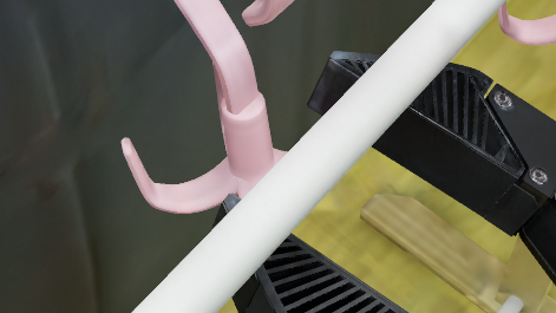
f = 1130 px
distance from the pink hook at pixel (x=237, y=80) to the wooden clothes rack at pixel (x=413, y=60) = 54 mm
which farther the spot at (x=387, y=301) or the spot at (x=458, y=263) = the spot at (x=458, y=263)
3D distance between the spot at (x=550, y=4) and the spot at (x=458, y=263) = 257 mm
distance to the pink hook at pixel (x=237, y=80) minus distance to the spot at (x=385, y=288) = -461 mm
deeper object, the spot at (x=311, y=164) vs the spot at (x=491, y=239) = the spot at (x=491, y=239)
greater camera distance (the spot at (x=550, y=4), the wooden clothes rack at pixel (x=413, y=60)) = the spot at (x=550, y=4)
